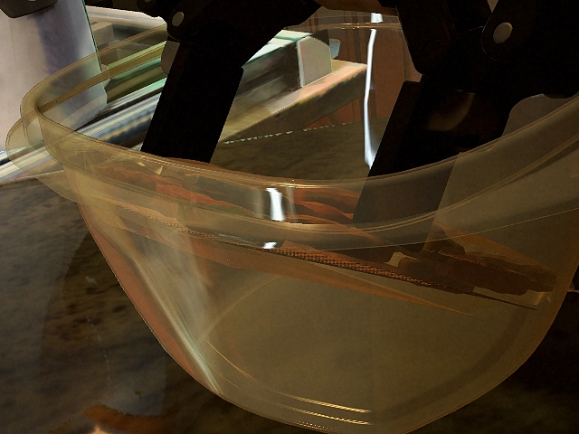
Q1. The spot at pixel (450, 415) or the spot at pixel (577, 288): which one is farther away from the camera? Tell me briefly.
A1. The spot at pixel (577, 288), I'd say.

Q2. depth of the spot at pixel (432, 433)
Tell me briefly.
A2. It's roughly 29.7 cm from the lens.

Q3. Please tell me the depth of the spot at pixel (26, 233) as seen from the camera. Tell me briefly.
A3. 44.4 cm from the camera.

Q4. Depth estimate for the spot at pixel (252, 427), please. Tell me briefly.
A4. Its depth is about 30.8 cm.

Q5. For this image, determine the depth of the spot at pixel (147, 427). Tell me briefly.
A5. Approximately 31.4 cm.

